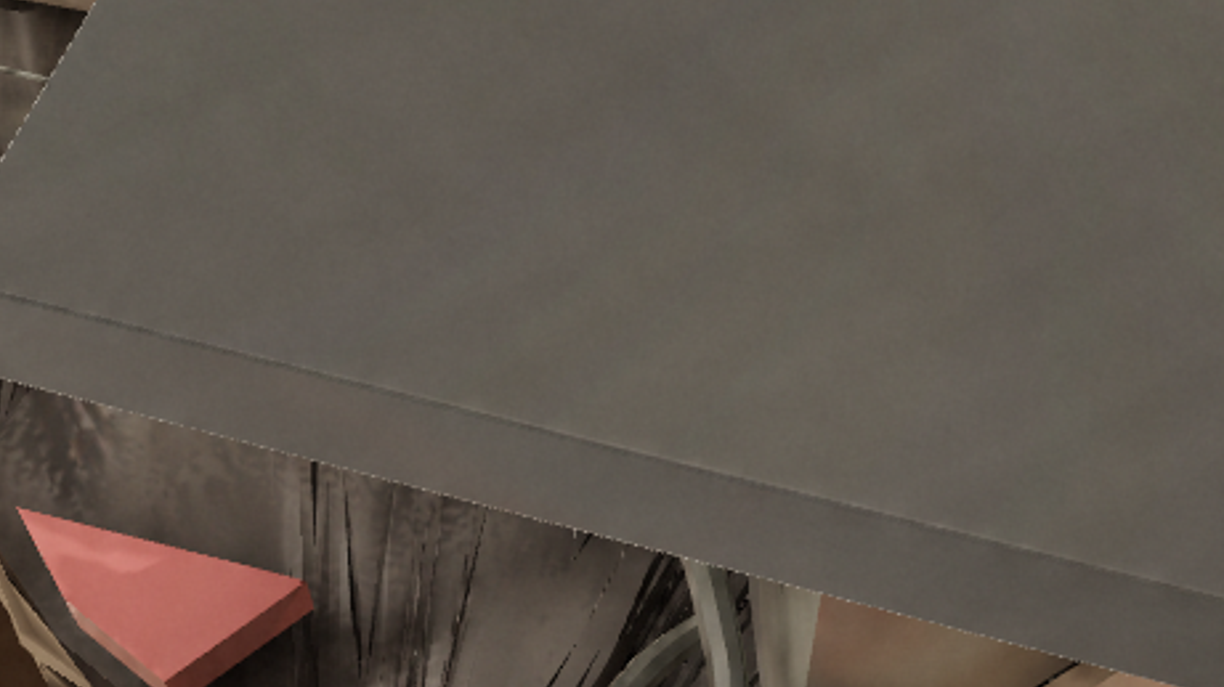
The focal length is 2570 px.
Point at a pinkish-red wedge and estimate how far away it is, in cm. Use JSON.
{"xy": [187, 648], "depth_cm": 35.1}
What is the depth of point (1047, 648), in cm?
26.4
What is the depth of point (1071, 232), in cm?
27.3
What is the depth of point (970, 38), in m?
0.29
